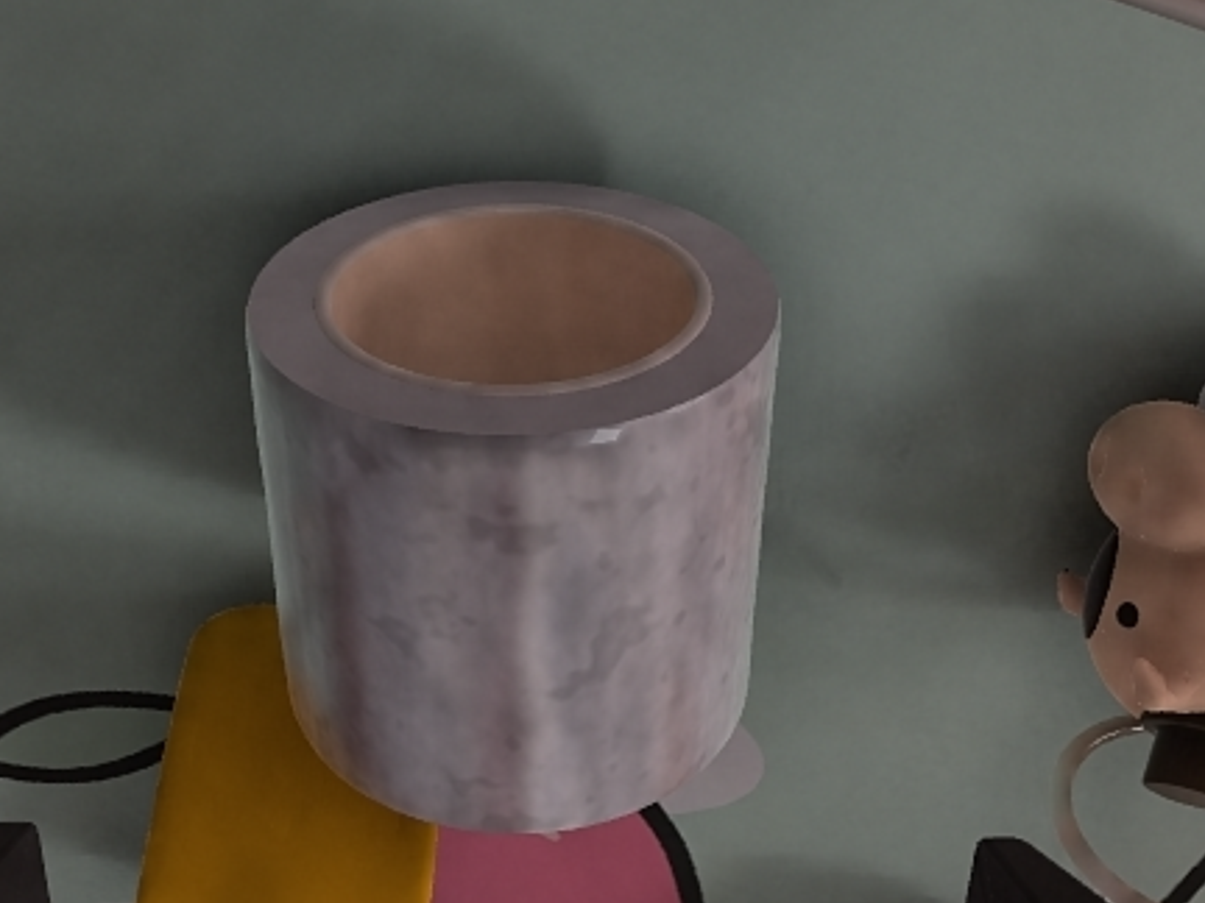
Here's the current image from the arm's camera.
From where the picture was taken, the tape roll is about 138 mm away.
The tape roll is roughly 42 mm across.
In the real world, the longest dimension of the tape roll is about 60 mm.
